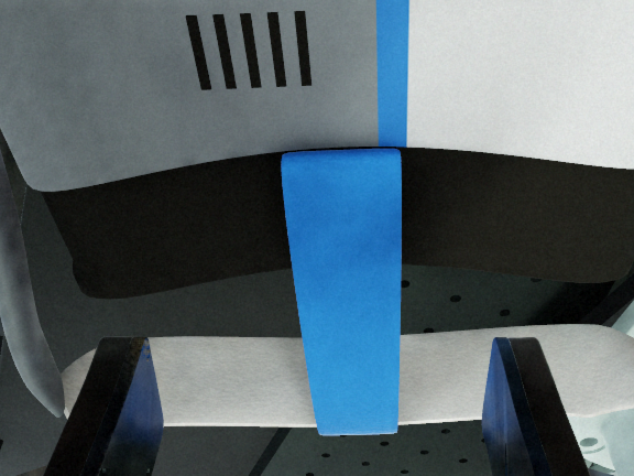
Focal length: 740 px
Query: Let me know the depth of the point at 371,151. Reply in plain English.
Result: Looks like 15.5 cm.
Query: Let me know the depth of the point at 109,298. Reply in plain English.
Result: Looks like 20.9 cm.
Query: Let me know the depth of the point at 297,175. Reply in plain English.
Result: Looks like 15.4 cm.
